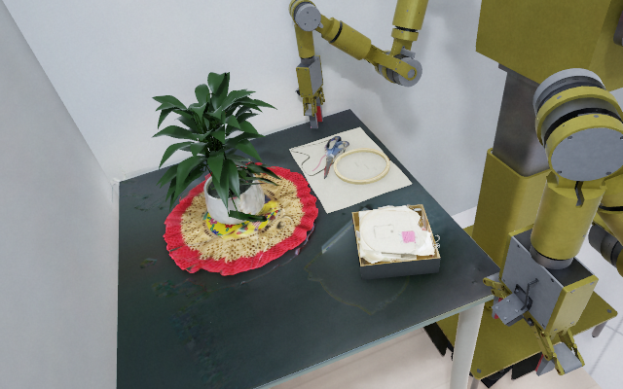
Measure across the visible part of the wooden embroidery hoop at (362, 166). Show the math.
Real span ≈ 15.7 cm
Endpoints: (334, 166), (390, 166)
Apparent span = 390 - 334 = 56 px
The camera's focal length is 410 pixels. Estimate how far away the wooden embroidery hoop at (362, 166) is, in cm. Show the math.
Depth = focal length · real span / apparent span = 410 · 15.7 / 56 = 114.9 cm
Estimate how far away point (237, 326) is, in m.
0.812
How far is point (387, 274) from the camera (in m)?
0.844
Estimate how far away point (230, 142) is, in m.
0.916
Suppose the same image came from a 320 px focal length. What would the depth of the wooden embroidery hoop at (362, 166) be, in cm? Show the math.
Depth = focal length · real span / apparent span = 320 · 15.7 / 56 = 89.7 cm
